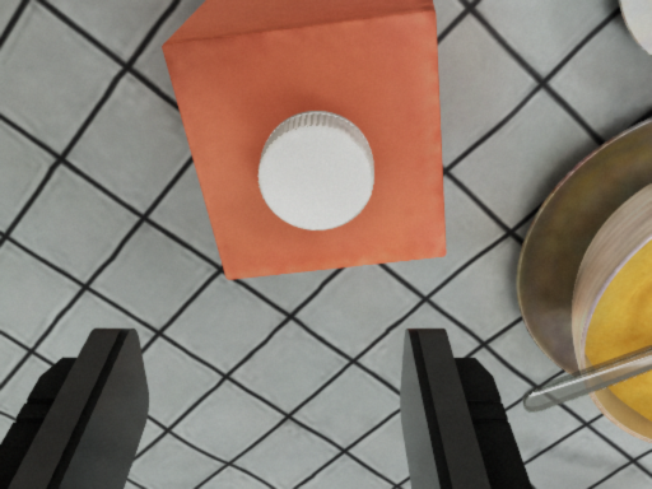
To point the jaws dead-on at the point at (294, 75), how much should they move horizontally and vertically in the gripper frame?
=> Right: 0 centimeters, then up: 4 centimeters
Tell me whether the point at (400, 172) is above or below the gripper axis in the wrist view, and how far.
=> Up: 1 centimeter
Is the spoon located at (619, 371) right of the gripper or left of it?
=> Right
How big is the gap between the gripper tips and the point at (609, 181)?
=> About 18 centimeters
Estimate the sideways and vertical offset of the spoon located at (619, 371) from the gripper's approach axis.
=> Right: 11 centimeters, then down: 7 centimeters
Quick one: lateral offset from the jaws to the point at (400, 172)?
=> Right: 3 centimeters
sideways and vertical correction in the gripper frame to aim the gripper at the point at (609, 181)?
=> Right: 12 centimeters, then down: 2 centimeters
